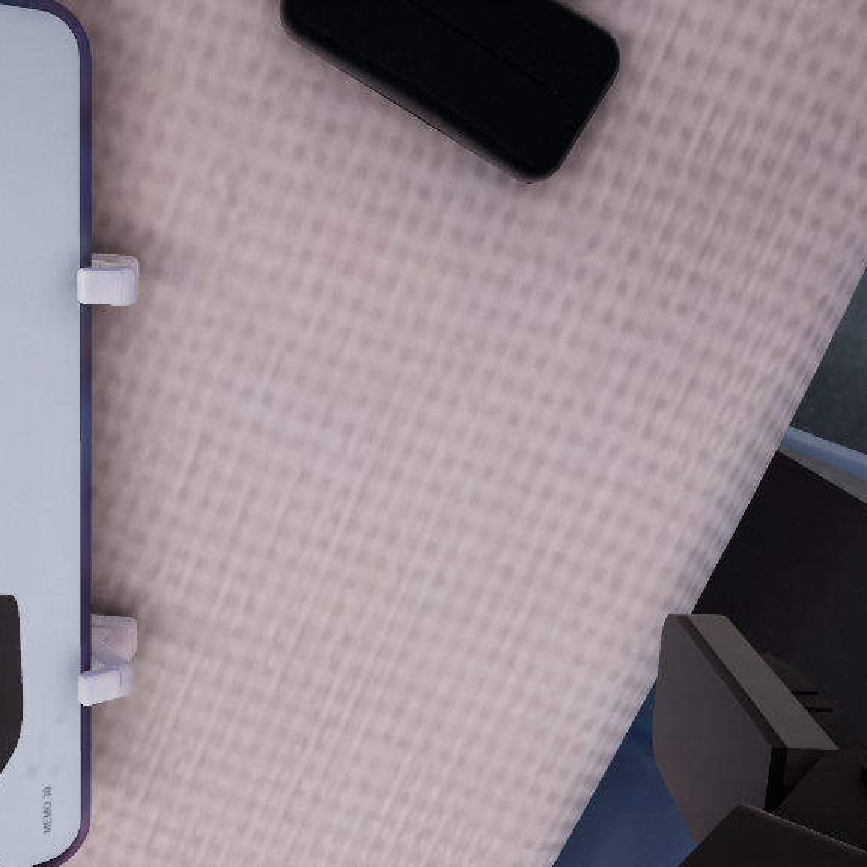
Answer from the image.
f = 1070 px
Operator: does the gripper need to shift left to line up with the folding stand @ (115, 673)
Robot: Yes.
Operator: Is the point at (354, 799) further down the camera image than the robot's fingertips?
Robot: Yes.
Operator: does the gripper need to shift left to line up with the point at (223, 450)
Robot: Yes.
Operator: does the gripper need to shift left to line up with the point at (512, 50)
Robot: No.
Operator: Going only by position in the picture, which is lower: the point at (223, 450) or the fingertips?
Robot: The fingertips.
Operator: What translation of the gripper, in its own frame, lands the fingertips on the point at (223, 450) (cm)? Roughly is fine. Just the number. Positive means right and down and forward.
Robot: (-5, +3, +25)
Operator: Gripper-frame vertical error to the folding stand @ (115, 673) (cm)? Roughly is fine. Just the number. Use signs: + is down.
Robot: +10
